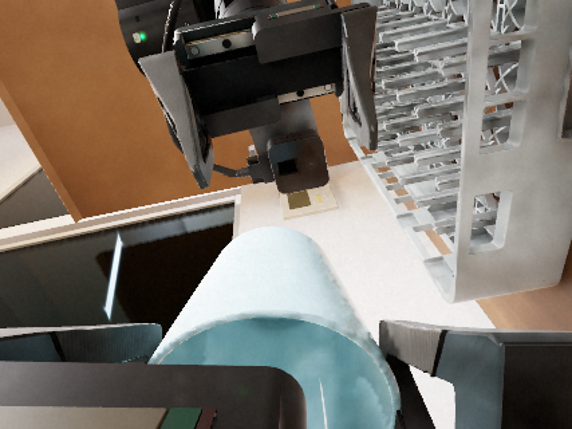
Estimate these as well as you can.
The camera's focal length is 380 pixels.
Tell me if the surface at <173, 263> is beyond 150 centimeters from the camera. Return a boolean.
Answer: False
How far from the camera would you say the surface at <547, 149> is? Reply in plain English.
Answer: Depth: 27.0 centimeters.
What's the depth of the surface at <204, 102> in this frame? Reply in plain English.
Answer: It's about 25.3 centimeters away.
Nearer to camera: the surface at <468, 313>, or the surface at <142, 150>? Reply in plain English.
Answer: Going with the surface at <468, 313>.
For the log: distance between the surface at <468, 313> and the surface at <164, 229>? Reply in plain English.
Answer: Straight line: 76.8 centimeters.
